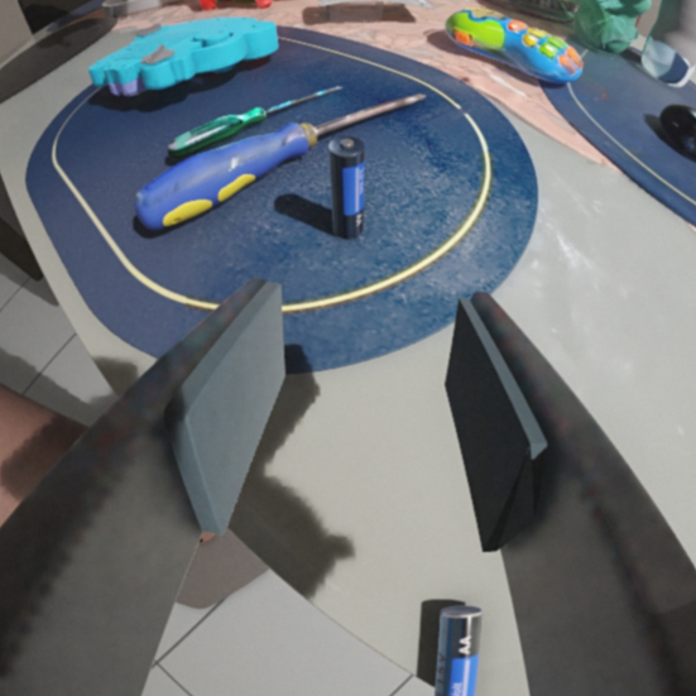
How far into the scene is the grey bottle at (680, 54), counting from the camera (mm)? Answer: ~235 mm
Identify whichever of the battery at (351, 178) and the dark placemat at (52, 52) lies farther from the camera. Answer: the dark placemat
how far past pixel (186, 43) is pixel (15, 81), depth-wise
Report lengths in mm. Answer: ~148 mm
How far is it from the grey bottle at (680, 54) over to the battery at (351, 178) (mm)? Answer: ~490 mm
